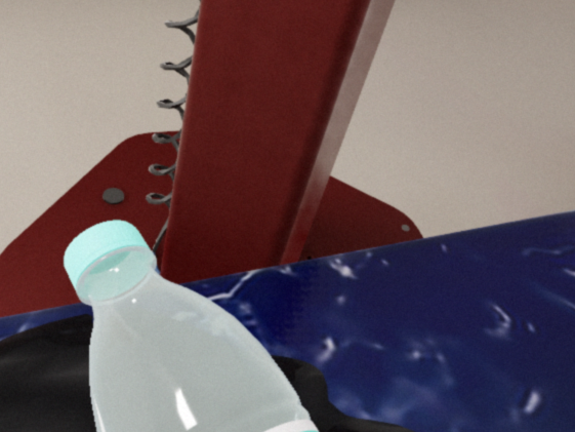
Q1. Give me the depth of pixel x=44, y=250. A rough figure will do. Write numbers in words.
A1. Eighty-six centimetres.

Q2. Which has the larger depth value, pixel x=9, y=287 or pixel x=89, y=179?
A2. Pixel x=89, y=179.

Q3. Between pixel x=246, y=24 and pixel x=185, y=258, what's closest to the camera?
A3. Pixel x=246, y=24.

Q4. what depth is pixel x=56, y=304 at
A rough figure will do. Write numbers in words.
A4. Eighty-two centimetres.

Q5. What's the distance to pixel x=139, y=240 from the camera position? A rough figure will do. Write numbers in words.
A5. Twenty-seven centimetres.

